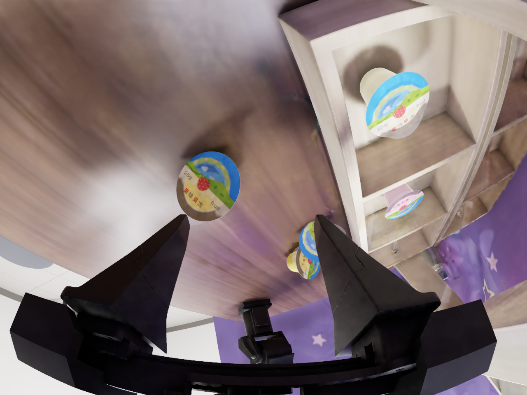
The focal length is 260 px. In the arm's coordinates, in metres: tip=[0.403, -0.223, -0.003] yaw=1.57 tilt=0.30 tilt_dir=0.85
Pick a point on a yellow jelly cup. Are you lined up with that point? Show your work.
Yellow jelly cup: at (203, 178)
Going straight down, the gripper lands at: (233, 143)
Gap right in the picture ≈ -0.024 m
Gap up in the picture ≈ -0.011 m
Picture right, in the arm's axes = (cos(yaw), sin(yaw)) = (cos(1.57), sin(1.57)) = (0.001, 1.000)
Picture up, in the arm's axes = (-sin(yaw), cos(yaw)) = (-1.000, 0.001)
Move = gap right · picture right + gap up · picture up = -0.024 · (0.001, 1.000) + (-0.011) · (-1.000, 0.001) = (0.011, -0.024) m
New position = tip + move = (0.403, -0.223) + (0.011, -0.024) = (0.414, -0.247) m
Distance to move = √(0.011² + (-0.024)²) = 0.026 m
Lined up (within 0.02 m)? 0.026 ≥ 0.02, so no
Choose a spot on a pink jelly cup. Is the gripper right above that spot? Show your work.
Pink jelly cup: at (403, 197)
Going straight down, the gripper lands at: (233, 143)
Gap right in the picture ≈ 0.156 m
Gap up in the picture ≈ -0.062 m
Picture right, in the arm's axes = (cos(yaw), sin(yaw)) = (cos(1.57), sin(1.57)) = (0.001, 1.000)
Picture up, in the arm's axes = (-sin(yaw), cos(yaw)) = (-1.000, 0.001)
Move = gap right · picture right + gap up · picture up = 0.156 · (0.001, 1.000) + (-0.062) · (-1.000, 0.001) = (0.062, 0.156) m
New position = tip + move = (0.403, -0.223) + (0.062, 0.156) = (0.465, -0.067) m
Distance to move = √(0.062² + 0.156²) = 0.168 m
Lined up (within 0.02 m)? 0.168 ≥ 0.02, so no
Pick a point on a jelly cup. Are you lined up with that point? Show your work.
Jelly cup: at (406, 94)
Going straight down, the gripper lands at: (233, 143)
Gap right in the picture ≈ 0.101 m
Gap up in the picture ≈ 0.055 m
Picture right, in the arm's axes = (cos(yaw), sin(yaw)) = (cos(1.57), sin(1.57)) = (0.001, 1.000)
Picture up, in the arm's axes = (-sin(yaw), cos(yaw)) = (-1.000, 0.001)
Move = gap right · picture right + gap up · picture up = 0.101 · (0.001, 1.000) + 0.055 · (-1.000, 0.001) = (-0.055, 0.101) m
New position = tip + move = (0.403, -0.223) + (-0.055, 0.101) = (0.348, -0.122) m
Distance to move = √((-0.055)² + 0.101²) = 0.115 m
Lined up (within 0.02 m)? 0.115 ≥ 0.02, so no
